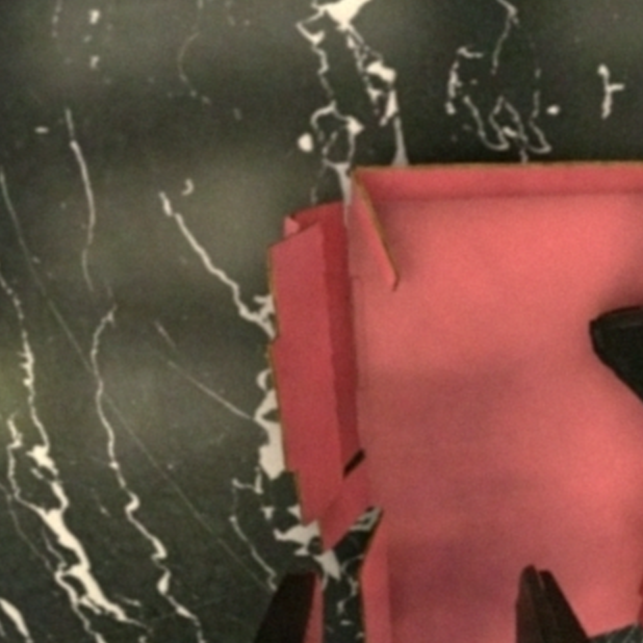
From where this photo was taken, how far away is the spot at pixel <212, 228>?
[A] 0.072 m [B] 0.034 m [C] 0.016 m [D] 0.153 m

[D] 0.153 m

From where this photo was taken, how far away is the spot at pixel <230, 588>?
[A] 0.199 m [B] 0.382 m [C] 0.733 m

[A] 0.199 m

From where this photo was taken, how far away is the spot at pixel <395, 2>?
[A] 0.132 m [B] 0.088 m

[A] 0.132 m

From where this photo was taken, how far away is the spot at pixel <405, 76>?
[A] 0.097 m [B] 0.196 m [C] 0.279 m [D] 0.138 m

[D] 0.138 m

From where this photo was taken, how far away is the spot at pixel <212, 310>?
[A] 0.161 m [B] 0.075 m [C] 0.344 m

[A] 0.161 m

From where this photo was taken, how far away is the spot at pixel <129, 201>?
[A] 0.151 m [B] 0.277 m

[A] 0.151 m

